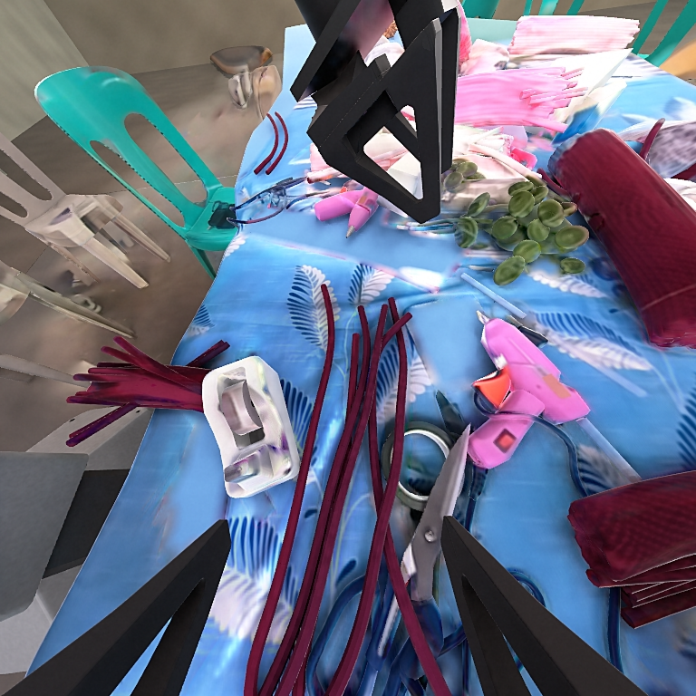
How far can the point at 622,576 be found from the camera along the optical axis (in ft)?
0.40

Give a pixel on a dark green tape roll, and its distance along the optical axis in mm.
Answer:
(420, 429), 176 mm

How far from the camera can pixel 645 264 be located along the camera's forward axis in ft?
0.71

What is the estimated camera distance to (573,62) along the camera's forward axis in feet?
1.23

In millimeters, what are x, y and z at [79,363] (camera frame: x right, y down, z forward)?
(-1374, 81, 1105)

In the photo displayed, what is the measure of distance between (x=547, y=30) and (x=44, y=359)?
2.39m

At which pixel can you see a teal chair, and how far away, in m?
(60, 95), 0.610 m

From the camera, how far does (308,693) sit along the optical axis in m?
0.12

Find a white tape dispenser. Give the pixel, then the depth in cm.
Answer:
[256, 394], 17.0 cm

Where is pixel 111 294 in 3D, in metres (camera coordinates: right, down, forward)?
(-1.447, -0.324, 1.320)

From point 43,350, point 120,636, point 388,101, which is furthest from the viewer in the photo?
point 43,350

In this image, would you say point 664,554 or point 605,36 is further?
point 605,36

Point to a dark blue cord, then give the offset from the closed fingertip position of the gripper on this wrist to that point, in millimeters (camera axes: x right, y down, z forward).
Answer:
(575,474), offset (173, 24, 77)

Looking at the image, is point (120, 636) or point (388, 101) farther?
point (388, 101)

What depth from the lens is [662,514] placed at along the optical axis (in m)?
0.13

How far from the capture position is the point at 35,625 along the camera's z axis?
38.4cm

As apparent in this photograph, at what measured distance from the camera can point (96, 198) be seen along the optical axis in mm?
1140

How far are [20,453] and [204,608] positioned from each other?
398 millimetres

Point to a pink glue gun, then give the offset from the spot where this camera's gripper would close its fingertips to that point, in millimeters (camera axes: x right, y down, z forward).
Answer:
[520,354], offset (153, -64, 103)

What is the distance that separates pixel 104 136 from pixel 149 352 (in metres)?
0.85

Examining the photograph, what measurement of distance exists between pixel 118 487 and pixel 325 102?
588 mm

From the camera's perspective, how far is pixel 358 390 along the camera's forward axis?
0.20 meters
